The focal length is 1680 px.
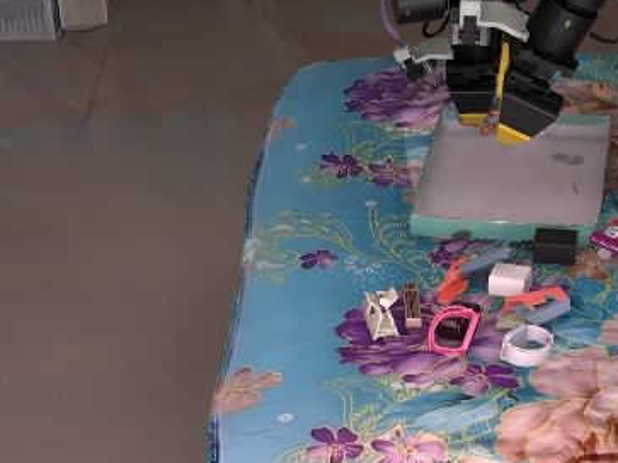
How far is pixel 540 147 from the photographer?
2.31 meters

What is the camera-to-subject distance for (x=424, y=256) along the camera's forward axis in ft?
6.85

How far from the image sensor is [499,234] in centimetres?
209.6

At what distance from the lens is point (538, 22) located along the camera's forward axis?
5.386 feet

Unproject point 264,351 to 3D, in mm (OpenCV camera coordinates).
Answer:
(-50, 137, 1911)

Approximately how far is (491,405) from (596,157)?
1.948ft

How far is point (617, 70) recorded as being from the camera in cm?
250.2

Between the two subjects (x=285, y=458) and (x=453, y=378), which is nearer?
(x=285, y=458)

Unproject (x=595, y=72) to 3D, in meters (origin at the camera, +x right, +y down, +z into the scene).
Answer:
(0.424, -0.236, 2.500)

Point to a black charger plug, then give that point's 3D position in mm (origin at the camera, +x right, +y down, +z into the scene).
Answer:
(559,251), at (303, 24, 2039)

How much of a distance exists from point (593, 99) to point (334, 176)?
16.64 inches

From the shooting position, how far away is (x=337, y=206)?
219.1 centimetres

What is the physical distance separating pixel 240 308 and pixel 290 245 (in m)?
0.14

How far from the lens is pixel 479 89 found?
7.085ft

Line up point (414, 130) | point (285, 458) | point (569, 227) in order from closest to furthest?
point (285, 458), point (569, 227), point (414, 130)

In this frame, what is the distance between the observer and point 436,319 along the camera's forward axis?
1903 mm

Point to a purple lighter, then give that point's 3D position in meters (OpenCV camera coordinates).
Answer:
(608, 240), at (0.362, 0.011, 2.040)

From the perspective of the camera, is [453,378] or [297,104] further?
[297,104]

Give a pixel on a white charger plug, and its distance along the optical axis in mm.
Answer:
(513, 274), 1985 mm

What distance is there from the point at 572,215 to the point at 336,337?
398mm
